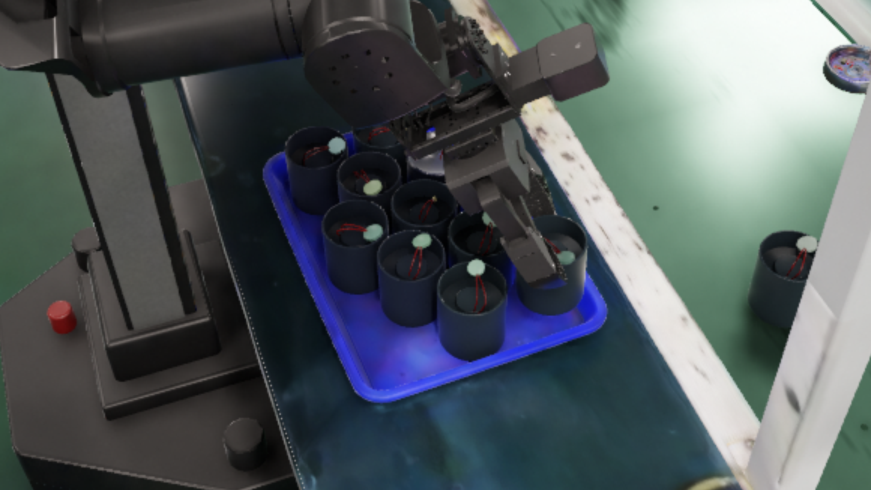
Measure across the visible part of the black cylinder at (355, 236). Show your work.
Physical size ≈ 9.0 cm
Edges: (355, 200), (355, 294)
Size in pixels = 294 - 200 = 94 px
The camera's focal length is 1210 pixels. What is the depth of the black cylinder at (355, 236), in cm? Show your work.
Depth = focal length * physical size / size in pixels = 1210 * 9.0 / 94 = 115.9 cm
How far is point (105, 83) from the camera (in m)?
0.846
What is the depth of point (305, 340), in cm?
113.1
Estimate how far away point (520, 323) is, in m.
1.134
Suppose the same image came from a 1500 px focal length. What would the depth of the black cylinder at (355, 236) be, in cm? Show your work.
Depth = focal length * physical size / size in pixels = 1500 * 9.0 / 94 = 143.6 cm
